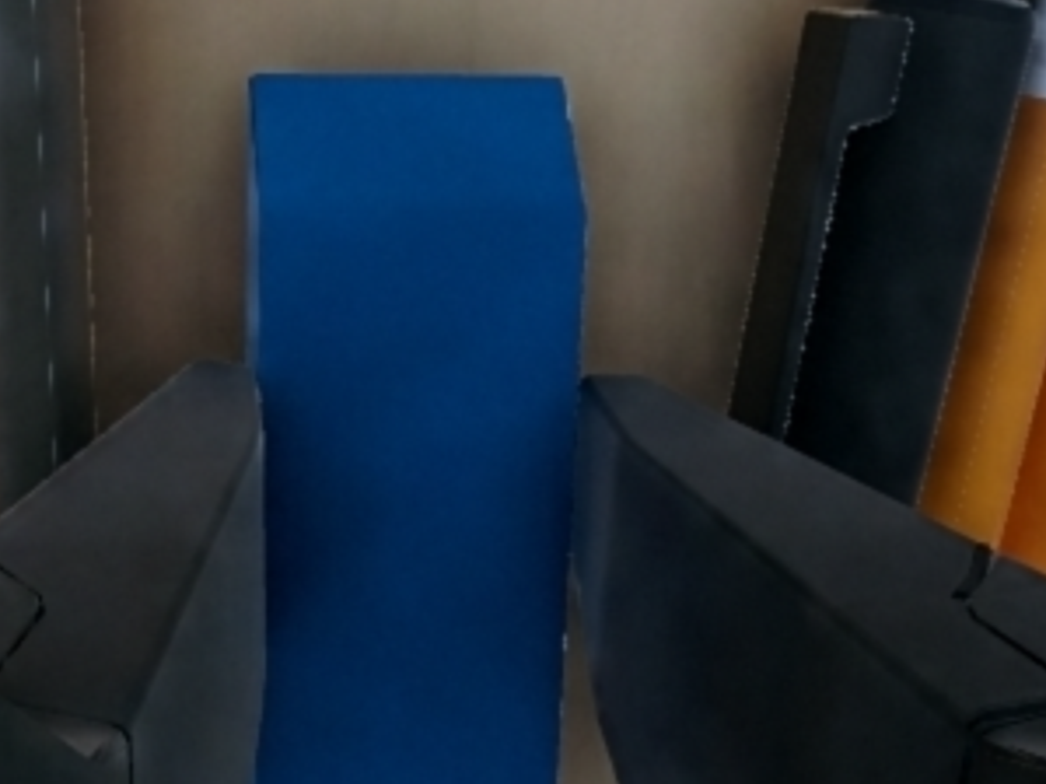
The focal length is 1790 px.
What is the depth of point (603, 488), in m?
0.100
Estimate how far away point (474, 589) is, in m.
0.108
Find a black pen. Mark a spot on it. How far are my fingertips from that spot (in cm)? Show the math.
Where the fingertips would meet: at (403, 450), depth ≈ 11.2 cm
Black pen: at (855, 208), depth ≈ 10.8 cm
Ahead = object depth - fingertip depth = 10.8 - 11.2 = -0.4 cm
Right of the fingertips ≈ 2.7 cm
Down from the fingertips ≈ -1.5 cm
Distance = sqrt(ahead^2 + right^2 + down^2) = sqrt((-0.4)^2 + 2.7^2 + (-1.5)^2) = 3.1 cm
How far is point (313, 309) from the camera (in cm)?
10.3
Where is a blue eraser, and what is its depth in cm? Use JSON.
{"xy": [379, 708], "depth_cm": 10.9}
